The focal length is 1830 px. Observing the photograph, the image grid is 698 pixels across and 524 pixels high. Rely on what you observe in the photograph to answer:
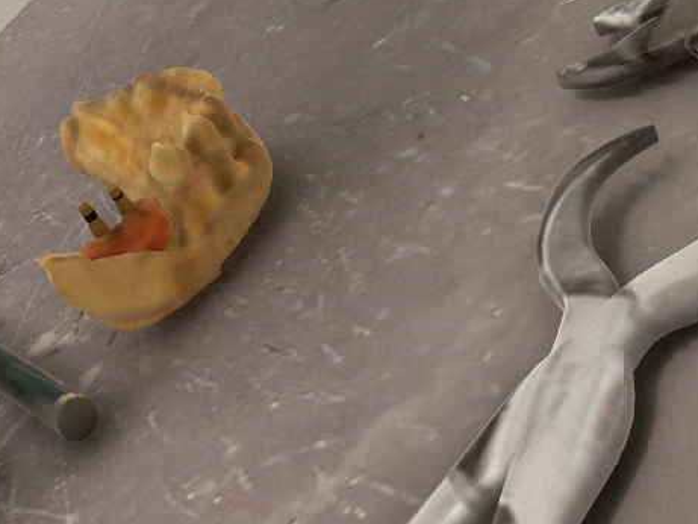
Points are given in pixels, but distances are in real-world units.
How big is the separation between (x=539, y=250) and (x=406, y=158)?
6.8 cm

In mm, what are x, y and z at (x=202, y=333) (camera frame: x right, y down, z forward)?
(-25, 12, 312)

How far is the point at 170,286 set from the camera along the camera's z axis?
0.317 m

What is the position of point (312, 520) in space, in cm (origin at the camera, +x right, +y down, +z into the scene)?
(-0.5, 3.6, 25.6)

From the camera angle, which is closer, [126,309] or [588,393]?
[588,393]

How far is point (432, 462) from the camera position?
251 mm

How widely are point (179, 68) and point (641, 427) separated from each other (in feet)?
0.455

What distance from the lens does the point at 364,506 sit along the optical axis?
25.2 centimetres

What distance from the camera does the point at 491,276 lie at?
0.911 feet

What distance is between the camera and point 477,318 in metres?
0.271

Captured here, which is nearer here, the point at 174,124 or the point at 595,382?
the point at 595,382

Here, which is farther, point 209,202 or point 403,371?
point 209,202

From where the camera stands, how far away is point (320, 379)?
282 mm

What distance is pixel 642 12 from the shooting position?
0.299m

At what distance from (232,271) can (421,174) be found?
0.039 meters

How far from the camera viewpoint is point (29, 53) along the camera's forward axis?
0.472 meters

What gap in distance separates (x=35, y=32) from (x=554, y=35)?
200mm
